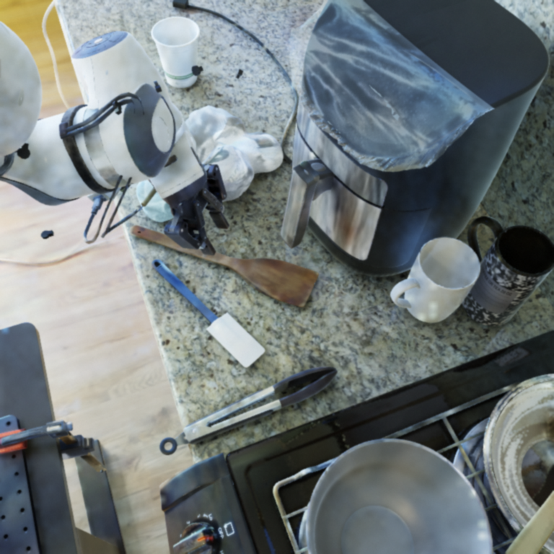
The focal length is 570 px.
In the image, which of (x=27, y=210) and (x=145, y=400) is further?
(x=27, y=210)

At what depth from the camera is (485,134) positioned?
2.286ft

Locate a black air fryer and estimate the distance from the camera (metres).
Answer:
(446, 90), 0.664 metres

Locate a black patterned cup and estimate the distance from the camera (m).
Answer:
(496,303), 0.844 m

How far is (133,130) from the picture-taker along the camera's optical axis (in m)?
0.607

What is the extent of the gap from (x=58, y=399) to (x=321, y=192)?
1.238 metres

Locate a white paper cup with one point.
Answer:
(178, 37)

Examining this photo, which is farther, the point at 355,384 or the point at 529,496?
the point at 355,384

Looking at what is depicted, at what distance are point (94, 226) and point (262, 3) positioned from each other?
41.02 inches

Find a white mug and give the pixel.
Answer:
[438, 260]

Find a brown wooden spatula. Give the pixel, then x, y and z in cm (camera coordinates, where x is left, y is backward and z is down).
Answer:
(284, 282), at (-1.2, -92.8, 0.9)

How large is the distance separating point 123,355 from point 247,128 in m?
0.955

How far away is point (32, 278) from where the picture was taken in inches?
75.14

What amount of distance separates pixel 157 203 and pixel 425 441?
561 millimetres

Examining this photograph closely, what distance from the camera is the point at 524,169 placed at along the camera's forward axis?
2.920 feet

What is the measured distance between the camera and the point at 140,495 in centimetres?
157.6

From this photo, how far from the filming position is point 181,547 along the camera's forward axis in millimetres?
718

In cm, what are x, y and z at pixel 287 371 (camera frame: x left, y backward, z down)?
(-1.6, -85.7, 14.2)

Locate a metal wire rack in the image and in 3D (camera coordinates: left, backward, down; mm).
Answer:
[488, 395], at (-300, -815, 168)

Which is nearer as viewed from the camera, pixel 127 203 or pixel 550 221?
pixel 550 221

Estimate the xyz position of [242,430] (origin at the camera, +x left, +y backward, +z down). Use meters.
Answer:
(0.049, -0.812, 0.217)

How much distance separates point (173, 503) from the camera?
76.9cm

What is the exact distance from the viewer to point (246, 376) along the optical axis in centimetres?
85.2
